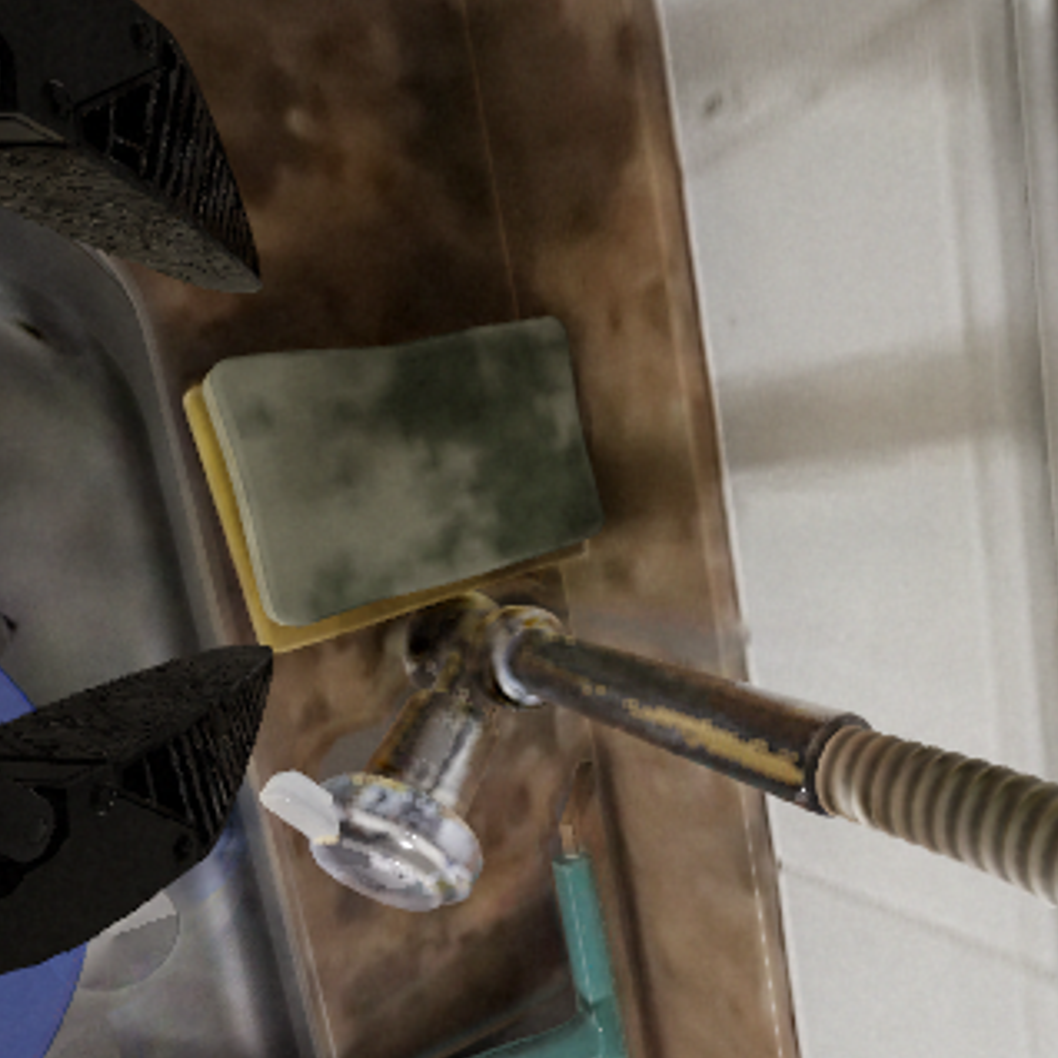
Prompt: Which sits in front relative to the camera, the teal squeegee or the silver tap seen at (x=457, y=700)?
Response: The silver tap

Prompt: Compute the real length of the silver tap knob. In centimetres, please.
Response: Approximately 5.7cm

